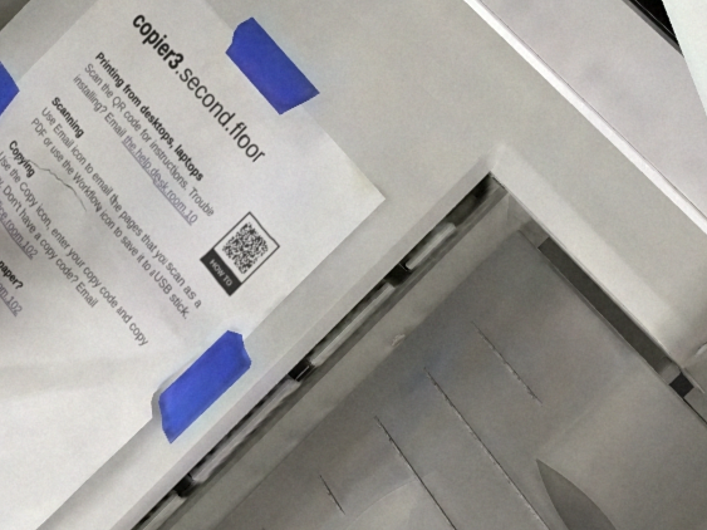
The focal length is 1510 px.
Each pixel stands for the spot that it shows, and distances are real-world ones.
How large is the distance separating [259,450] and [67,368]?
0.11 metres

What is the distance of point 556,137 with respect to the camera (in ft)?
2.45

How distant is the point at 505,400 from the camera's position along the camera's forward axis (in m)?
0.79

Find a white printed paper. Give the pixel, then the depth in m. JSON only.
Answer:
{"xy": [212, 200], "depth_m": 0.808}

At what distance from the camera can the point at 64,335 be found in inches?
32.33

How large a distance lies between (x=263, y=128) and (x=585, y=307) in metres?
0.19

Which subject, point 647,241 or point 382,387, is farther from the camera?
point 382,387

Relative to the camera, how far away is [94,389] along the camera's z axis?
800mm

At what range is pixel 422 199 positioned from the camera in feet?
2.51

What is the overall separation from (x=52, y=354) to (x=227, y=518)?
0.14 m

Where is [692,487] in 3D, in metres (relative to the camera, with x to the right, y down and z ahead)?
(0.161, 0.106, 0.709)

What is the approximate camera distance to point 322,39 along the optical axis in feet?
2.65

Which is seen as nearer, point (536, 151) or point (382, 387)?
point (536, 151)

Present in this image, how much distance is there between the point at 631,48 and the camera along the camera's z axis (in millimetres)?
315

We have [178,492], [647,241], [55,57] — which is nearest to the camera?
[647,241]

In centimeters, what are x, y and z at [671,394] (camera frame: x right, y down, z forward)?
(15.8, 6.4, 74.3)

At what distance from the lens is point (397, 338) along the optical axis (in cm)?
84.4

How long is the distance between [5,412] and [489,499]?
26.2 centimetres
